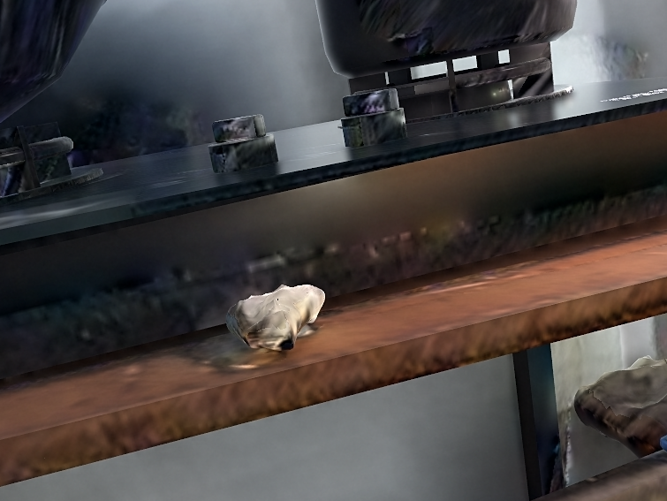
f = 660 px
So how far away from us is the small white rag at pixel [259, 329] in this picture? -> The depth is 334 millimetres.
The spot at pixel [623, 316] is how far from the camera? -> Around 381 millimetres.
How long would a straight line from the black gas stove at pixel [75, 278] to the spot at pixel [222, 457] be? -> approx 504 millimetres
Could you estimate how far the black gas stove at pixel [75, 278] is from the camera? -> 349 millimetres or so.
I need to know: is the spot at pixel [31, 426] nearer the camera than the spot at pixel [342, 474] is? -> yes
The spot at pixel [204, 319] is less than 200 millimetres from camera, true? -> no
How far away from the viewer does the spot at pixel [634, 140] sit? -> I'd say 449 millimetres.
